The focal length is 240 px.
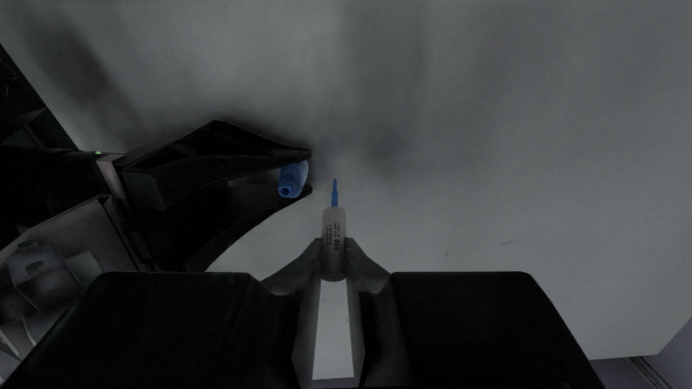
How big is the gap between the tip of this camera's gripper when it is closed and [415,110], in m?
0.136

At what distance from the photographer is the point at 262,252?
285mm

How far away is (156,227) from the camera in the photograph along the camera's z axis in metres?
0.133

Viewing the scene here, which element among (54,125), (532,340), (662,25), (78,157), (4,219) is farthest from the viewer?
(54,125)

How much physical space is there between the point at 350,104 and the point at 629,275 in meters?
0.418

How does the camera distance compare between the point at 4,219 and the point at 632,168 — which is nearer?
the point at 4,219

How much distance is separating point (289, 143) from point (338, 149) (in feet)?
0.149

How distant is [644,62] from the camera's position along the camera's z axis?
187 mm

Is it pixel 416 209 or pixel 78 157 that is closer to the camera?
pixel 78 157

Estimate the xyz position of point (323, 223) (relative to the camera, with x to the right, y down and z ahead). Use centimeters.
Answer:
(-1.4, 1.8, 14.8)

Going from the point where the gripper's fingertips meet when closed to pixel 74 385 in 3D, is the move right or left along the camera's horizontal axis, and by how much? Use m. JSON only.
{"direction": "left", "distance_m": 0.020}

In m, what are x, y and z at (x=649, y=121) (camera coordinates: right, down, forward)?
(0.269, -0.065, 0.209)

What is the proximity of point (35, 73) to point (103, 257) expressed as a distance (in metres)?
0.193

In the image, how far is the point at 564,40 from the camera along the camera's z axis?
0.180 m

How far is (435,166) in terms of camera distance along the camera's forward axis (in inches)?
9.06

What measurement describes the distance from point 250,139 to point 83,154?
103mm

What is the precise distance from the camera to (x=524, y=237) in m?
0.274

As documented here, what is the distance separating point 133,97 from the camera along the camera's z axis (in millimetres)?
200

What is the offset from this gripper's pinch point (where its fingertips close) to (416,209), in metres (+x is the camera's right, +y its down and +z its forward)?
(0.084, -0.009, 0.115)

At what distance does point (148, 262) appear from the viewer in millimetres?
137

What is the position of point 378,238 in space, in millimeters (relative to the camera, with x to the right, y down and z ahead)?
(38, 51, 274)

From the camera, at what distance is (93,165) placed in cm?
11.3

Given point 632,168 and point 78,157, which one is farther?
point 632,168

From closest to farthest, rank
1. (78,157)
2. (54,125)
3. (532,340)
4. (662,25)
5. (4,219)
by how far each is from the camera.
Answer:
(532,340) < (4,219) < (78,157) < (662,25) < (54,125)

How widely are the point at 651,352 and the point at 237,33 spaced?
74.0 cm

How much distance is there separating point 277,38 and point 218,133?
0.085 m

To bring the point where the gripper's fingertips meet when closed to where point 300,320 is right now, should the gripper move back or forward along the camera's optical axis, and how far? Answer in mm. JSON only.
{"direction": "back", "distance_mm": 75}
